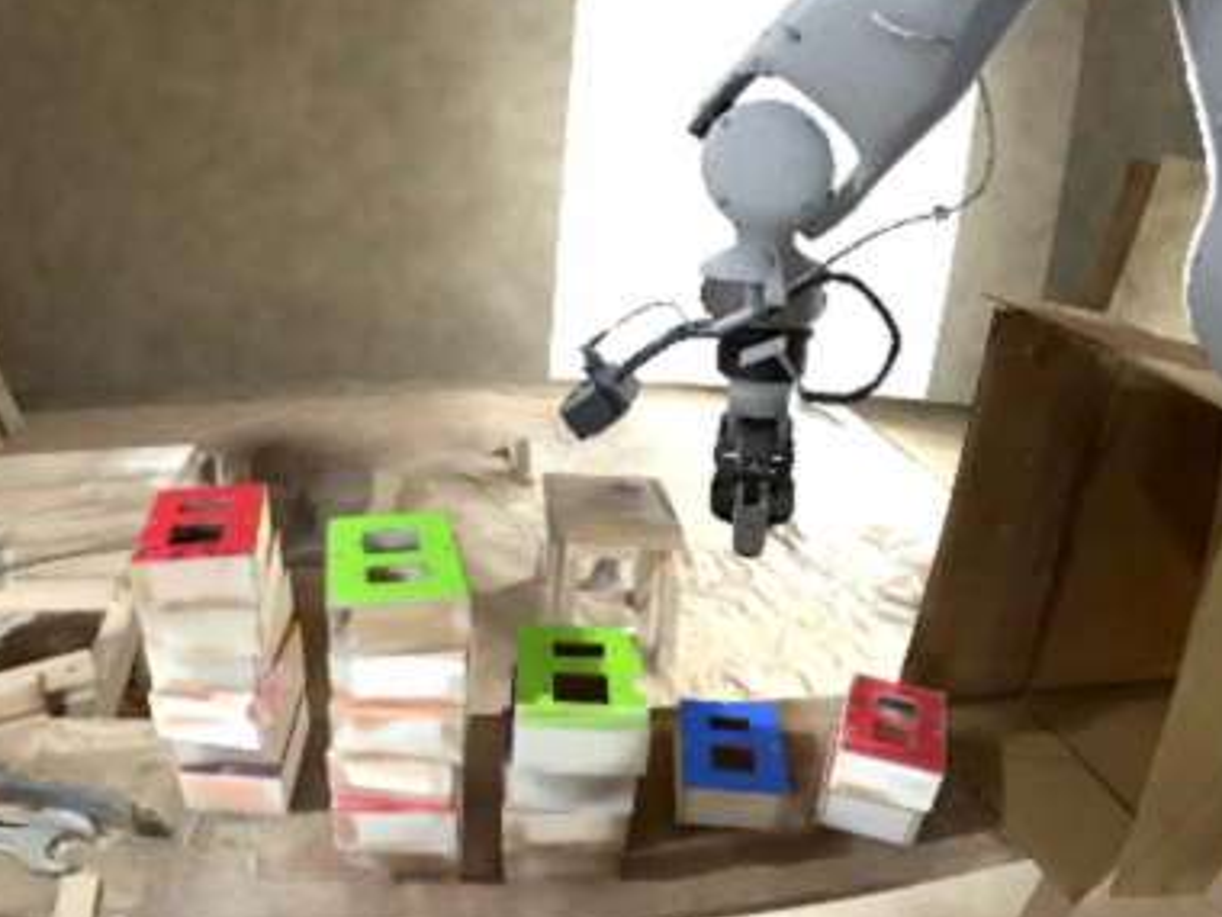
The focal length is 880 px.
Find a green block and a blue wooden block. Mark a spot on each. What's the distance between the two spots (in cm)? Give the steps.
Green block: at (403, 612), depth ≈ 48.4 cm
Blue wooden block: at (715, 780), depth ≈ 64.6 cm
Gap in the image plane ≈ 23.7 cm
Depth gap = 64.6 − 48.4 = 16.2 cm
Total distance = √(gap in the image plane² + depth gap²) = √(23.7² + 16.2²) = 28.7 cm
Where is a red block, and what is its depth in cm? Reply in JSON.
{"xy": [165, 564], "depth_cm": 49.6}
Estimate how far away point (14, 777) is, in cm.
57.6
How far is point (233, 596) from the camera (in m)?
0.519
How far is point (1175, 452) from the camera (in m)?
0.721
